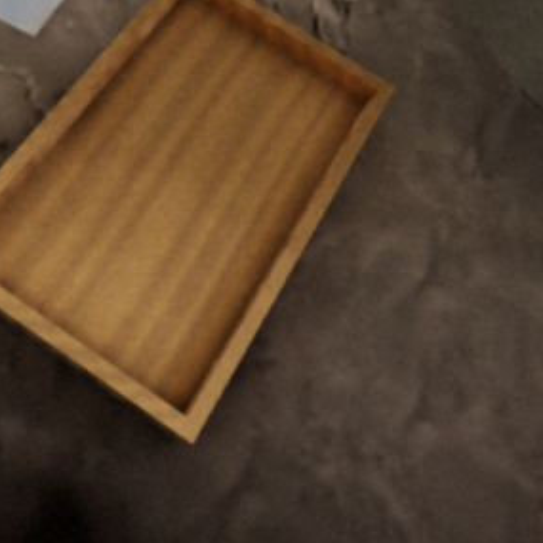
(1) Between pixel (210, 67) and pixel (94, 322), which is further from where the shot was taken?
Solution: pixel (210, 67)
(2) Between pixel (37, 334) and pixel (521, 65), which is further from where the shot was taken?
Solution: pixel (521, 65)
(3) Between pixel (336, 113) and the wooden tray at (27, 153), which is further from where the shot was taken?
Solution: pixel (336, 113)
